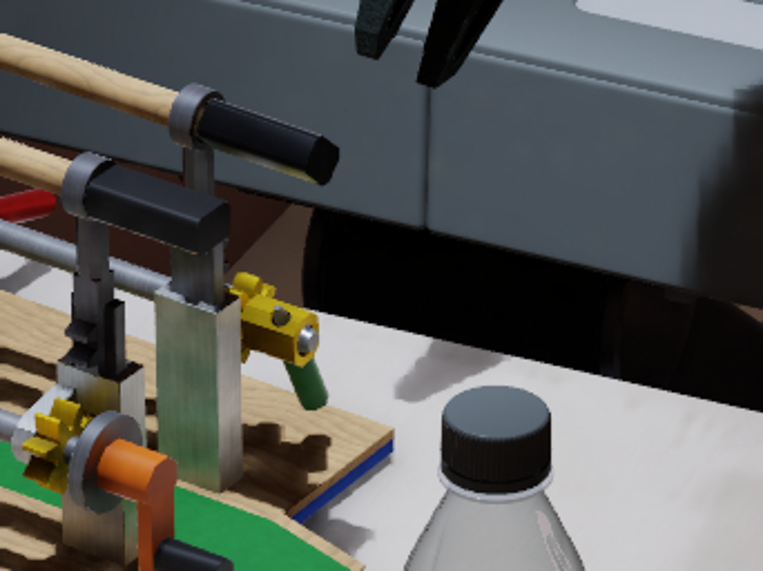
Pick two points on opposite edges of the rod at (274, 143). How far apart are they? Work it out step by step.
True size ≈ 4.9 cm
Edges: (196, 117), (336, 165)
Apparent size = √((336 - 196)² + (165 - 117)²) = 148 px
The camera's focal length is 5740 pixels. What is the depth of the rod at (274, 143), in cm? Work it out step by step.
Depth = focal length · true size / apparent size = 5740 · 4.9 / 148 = 190.0 cm
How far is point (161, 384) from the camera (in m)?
1.963
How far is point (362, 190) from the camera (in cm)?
231.7
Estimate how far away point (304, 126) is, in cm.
231.4
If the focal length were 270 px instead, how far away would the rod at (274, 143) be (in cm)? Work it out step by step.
Depth = focal length · true size / apparent size = 270 · 4.9 / 148 = 8.9 cm
